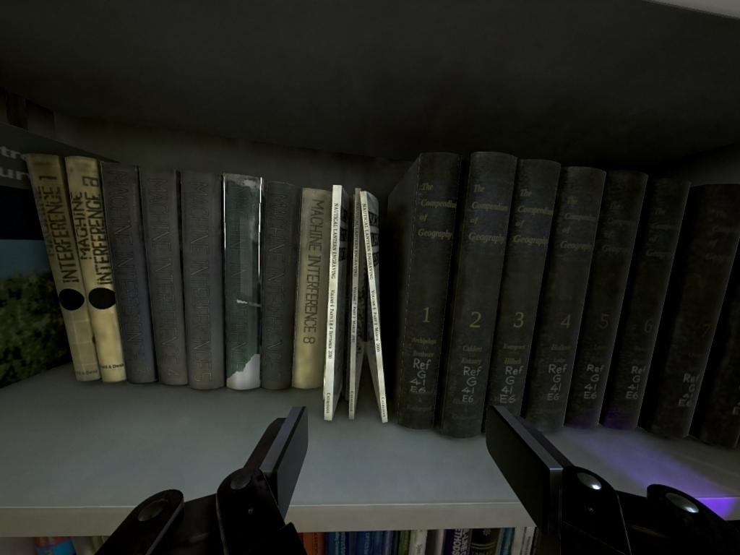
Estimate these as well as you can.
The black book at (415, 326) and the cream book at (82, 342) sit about 38 centimeters from each other.
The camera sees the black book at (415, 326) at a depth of 24 centimeters.
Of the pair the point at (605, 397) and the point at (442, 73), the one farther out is the point at (605, 397).
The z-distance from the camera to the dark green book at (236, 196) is 26 centimeters.
